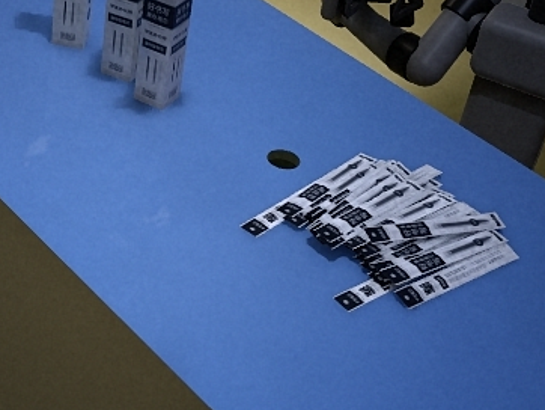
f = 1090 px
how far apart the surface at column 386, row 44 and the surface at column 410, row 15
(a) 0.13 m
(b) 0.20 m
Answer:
(b) 0.20 m
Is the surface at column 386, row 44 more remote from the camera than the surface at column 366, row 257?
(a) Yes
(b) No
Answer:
(a) Yes
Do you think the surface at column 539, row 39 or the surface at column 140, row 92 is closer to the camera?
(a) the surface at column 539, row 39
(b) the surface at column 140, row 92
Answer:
(b) the surface at column 140, row 92
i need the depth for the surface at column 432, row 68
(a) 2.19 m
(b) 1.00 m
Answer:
(a) 2.19 m
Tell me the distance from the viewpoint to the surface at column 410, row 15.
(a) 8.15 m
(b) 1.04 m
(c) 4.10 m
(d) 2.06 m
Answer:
(d) 2.06 m
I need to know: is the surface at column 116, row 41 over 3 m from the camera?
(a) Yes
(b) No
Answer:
(b) No
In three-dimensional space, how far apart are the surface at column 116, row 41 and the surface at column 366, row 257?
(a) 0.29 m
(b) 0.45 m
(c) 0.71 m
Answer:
(b) 0.45 m
